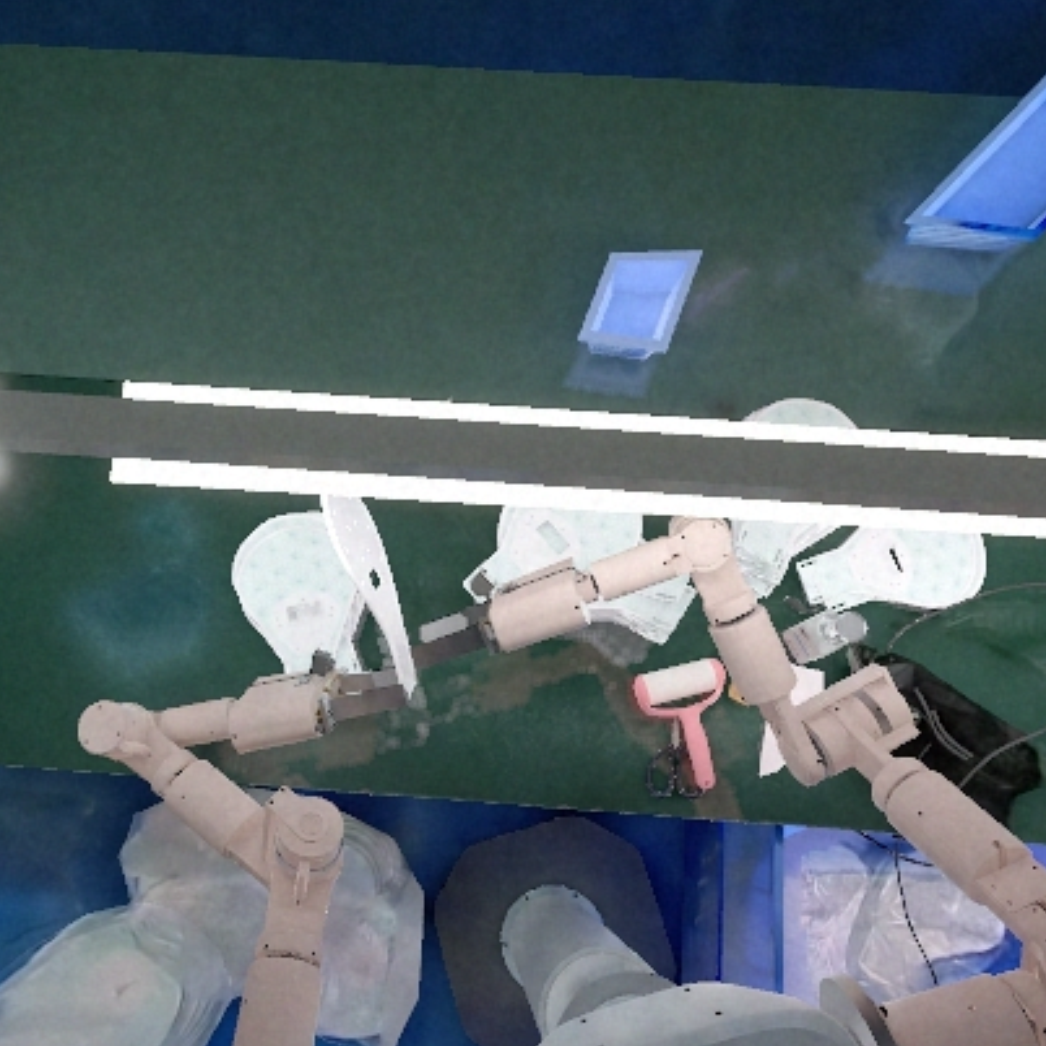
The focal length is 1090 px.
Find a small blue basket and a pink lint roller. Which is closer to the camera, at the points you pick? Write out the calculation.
Small blue basket: at (625, 329), depth ≈ 175.7 cm
Pink lint roller: at (696, 740), depth ≈ 155.3 cm
Comparison: 155.3 < 175.7
Answer: pink lint roller
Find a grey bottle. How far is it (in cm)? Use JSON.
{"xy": [836, 625], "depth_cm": 150.1}
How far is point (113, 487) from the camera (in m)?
1.715
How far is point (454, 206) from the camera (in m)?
1.822
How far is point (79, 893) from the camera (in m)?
2.280
